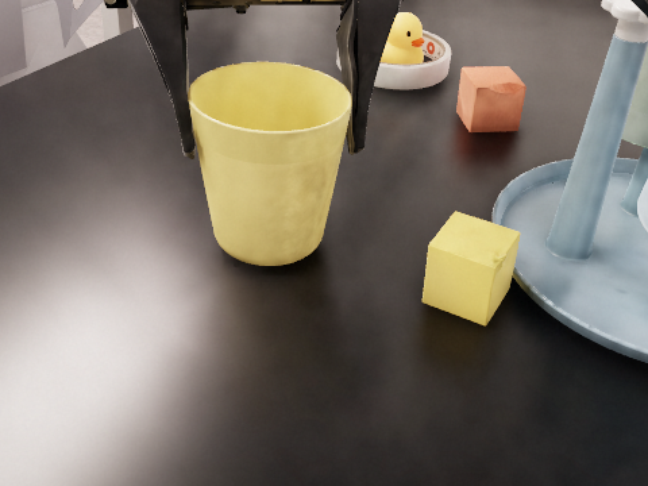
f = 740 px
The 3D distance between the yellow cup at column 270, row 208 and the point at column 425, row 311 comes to 9 cm.
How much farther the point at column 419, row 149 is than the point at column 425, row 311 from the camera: 13 cm.
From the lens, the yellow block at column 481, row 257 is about 33 cm away.
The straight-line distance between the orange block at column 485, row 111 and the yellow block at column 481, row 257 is 19 cm.
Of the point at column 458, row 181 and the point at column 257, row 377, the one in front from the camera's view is the point at column 257, row 377.
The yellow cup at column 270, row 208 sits 34 cm from the camera.
